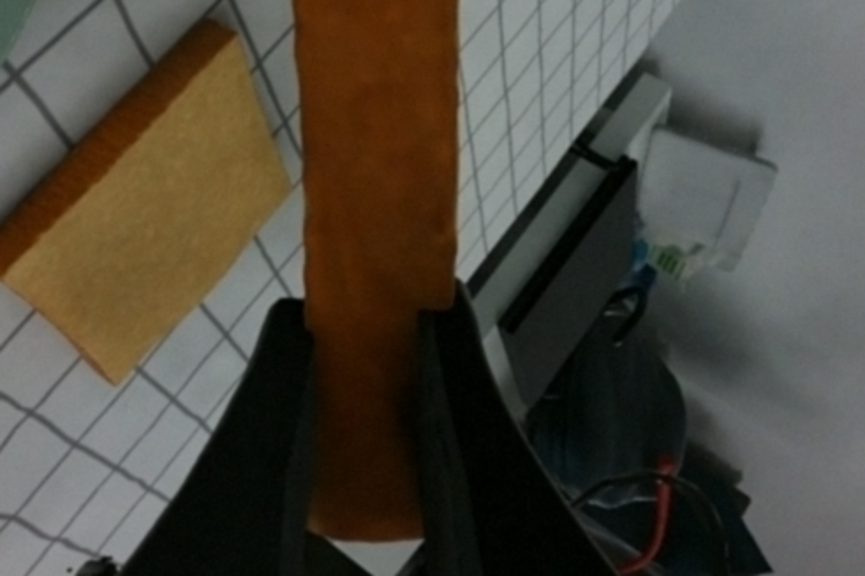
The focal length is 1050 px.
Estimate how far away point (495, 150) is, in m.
0.710
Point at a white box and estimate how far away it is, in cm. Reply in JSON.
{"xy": [703, 177], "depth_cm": 121.2}
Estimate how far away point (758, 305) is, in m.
1.539
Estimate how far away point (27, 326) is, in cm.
38.2
